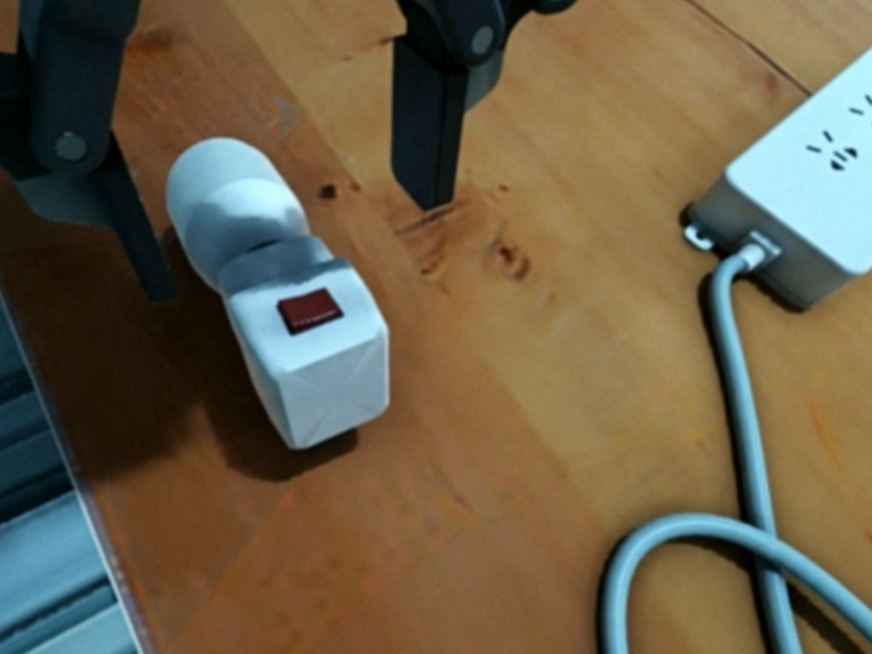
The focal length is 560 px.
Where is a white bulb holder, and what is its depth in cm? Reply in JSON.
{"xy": [313, 340], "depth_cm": 15.5}
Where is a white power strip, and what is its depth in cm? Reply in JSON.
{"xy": [811, 210], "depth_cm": 24.7}
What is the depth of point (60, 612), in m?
0.201
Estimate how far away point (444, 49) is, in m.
0.120
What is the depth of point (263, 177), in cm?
20.5
